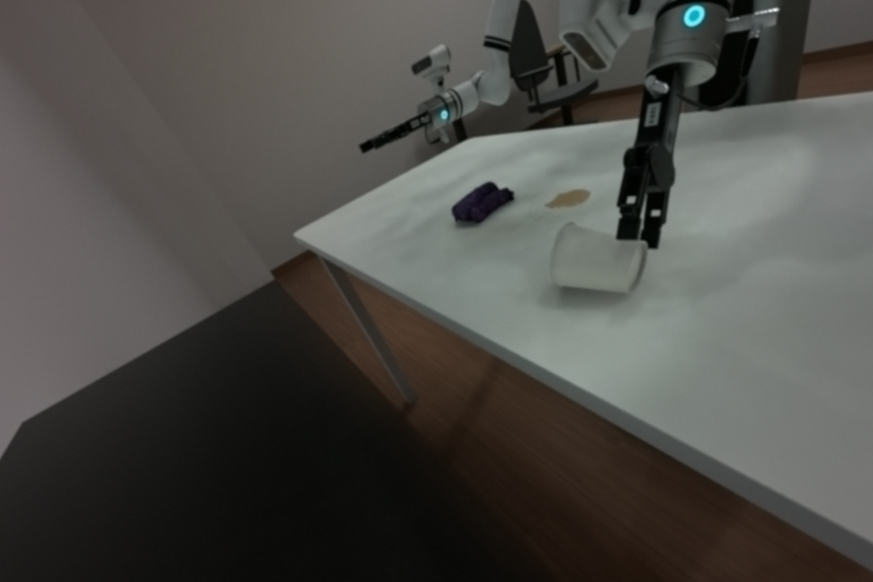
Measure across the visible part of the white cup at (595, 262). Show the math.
Actual span ≈ 10.1 cm
Edges: (550, 250), (642, 275)
Apparent span = √((642 - 550)² + (275 - 250)²) = 95 px
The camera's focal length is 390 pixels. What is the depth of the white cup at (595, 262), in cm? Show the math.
Distance from the camera = focal length × actual span / apparent span = 390 × 10.1 / 95 = 41.5 cm
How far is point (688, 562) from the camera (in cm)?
83.5
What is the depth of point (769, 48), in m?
0.72
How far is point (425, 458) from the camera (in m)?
1.30
